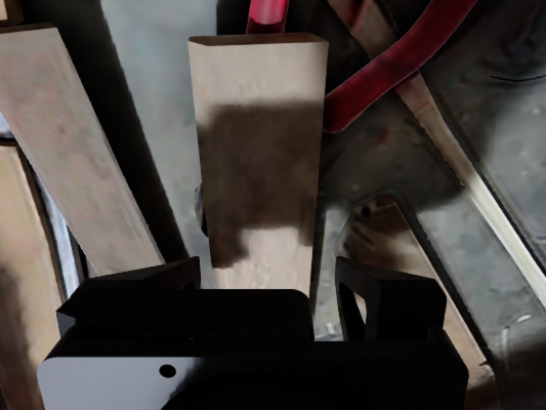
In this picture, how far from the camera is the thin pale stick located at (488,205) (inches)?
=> 8.4 in
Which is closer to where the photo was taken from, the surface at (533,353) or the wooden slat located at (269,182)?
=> The wooden slat located at (269,182)
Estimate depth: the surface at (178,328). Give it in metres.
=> 0.110 m
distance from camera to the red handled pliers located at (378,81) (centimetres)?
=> 15.8 cm
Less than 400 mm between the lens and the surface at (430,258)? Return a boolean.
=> True
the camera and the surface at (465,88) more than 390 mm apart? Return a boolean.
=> False
